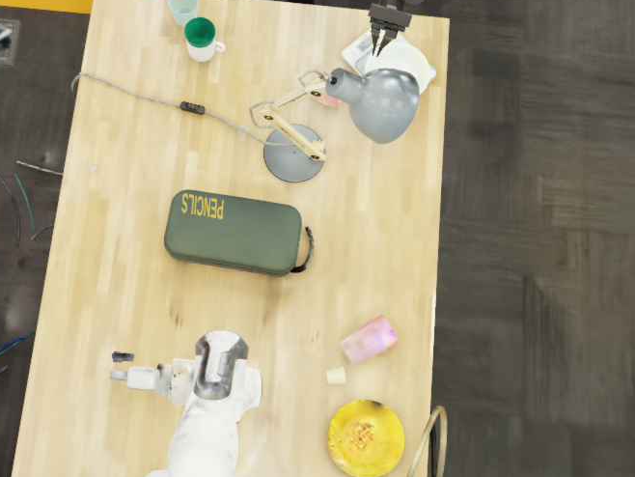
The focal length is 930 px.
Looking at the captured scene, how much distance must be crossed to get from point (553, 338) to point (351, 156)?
105.1 cm

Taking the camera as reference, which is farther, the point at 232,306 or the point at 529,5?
the point at 529,5

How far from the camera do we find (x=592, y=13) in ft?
10.593

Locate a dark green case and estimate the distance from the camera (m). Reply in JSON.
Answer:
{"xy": [195, 234], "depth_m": 2.099}

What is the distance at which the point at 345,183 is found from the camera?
2.238 meters

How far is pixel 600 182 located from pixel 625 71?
16.16 inches

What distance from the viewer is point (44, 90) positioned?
3.009m

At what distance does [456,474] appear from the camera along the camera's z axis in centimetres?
278.8

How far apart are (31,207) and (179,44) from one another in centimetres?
90.7

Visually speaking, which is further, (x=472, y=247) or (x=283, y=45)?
(x=472, y=247)

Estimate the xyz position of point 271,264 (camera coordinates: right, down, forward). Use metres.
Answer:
(-0.104, 0.057, 2.095)

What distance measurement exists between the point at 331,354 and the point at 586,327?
3.725ft

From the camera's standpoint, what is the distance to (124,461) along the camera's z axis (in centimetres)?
203.2

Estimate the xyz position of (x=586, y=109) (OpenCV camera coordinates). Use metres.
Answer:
(0.890, -0.428, 3.131)

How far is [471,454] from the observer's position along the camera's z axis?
2.807 meters

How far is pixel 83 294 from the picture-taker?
2.120m

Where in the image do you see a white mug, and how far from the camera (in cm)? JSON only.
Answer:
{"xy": [195, 36], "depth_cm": 228.9}

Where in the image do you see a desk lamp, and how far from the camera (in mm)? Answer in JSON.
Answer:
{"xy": [381, 109], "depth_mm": 1781}

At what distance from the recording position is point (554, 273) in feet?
9.755

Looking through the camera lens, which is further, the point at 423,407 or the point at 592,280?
the point at 592,280

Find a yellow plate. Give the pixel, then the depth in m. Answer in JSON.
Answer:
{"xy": [380, 439], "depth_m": 2.080}
